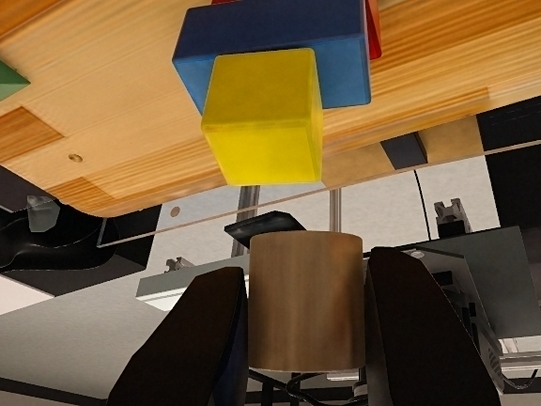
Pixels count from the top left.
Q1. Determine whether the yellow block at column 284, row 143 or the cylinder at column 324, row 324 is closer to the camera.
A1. It looks like the cylinder is nearer.

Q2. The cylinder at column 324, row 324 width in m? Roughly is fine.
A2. The cylinder at column 324, row 324: about 0.03 m.

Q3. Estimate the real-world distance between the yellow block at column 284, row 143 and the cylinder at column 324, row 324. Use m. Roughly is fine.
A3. The distance is about 0.05 m.

